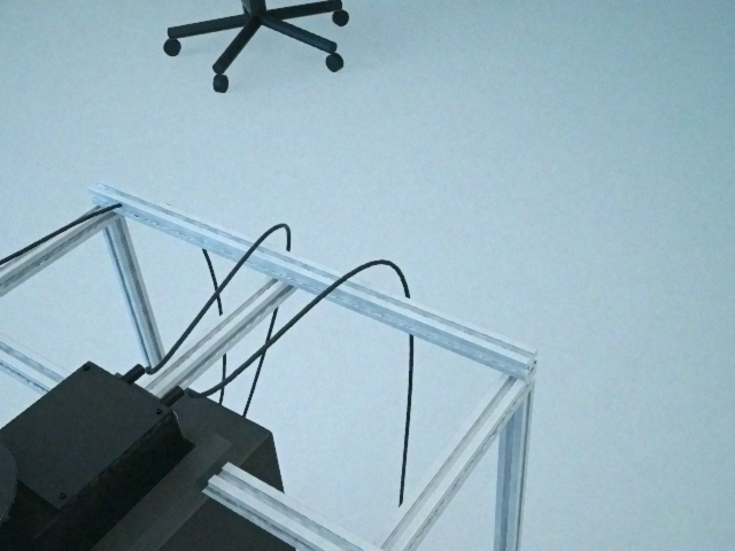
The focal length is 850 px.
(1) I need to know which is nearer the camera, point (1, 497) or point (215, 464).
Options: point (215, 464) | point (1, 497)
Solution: point (1, 497)
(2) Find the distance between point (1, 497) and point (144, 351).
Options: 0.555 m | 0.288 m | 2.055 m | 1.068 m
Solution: 0.555 m
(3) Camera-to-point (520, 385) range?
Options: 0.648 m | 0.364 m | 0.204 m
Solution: 0.648 m
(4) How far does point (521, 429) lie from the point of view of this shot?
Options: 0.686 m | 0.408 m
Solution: 0.686 m
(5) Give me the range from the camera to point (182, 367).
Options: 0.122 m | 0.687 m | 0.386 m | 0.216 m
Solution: 0.687 m
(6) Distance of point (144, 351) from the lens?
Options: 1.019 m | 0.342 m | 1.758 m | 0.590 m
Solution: 1.019 m
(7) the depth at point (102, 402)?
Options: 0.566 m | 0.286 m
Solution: 0.566 m
